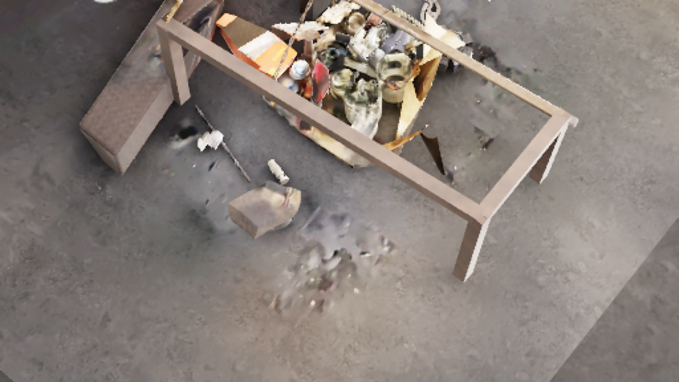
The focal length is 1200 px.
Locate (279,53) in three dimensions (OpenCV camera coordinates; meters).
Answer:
(-0.098, -0.223, 1.952)

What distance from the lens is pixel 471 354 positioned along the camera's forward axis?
5.889 feet

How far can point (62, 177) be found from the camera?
186.5cm

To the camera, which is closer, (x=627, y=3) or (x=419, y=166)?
(x=419, y=166)

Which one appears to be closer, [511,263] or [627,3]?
[511,263]

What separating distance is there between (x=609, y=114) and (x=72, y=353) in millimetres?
936

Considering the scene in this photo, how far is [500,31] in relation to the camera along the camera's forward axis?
2.038 meters

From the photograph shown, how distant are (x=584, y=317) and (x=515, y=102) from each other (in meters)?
0.381

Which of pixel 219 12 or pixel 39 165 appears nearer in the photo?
pixel 39 165

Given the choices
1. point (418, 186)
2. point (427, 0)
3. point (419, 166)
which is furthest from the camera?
point (427, 0)

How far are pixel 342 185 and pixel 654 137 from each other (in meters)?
0.517

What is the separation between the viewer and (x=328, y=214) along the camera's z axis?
6.190 feet

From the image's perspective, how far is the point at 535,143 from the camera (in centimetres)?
171.4

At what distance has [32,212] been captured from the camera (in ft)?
6.059

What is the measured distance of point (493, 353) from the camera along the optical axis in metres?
1.797

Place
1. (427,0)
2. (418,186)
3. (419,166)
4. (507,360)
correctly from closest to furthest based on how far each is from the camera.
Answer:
(418,186) → (507,360) → (419,166) → (427,0)

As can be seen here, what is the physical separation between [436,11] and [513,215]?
1.284 feet

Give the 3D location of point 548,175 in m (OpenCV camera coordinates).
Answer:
(0.335, -0.024, 1.924)

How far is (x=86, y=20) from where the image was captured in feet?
6.433

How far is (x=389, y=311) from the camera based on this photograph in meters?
1.821

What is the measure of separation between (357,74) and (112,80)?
39.6 centimetres

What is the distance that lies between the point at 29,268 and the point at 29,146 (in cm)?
18.9

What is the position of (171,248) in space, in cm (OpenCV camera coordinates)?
(-25.9, 8.9, 185.6)
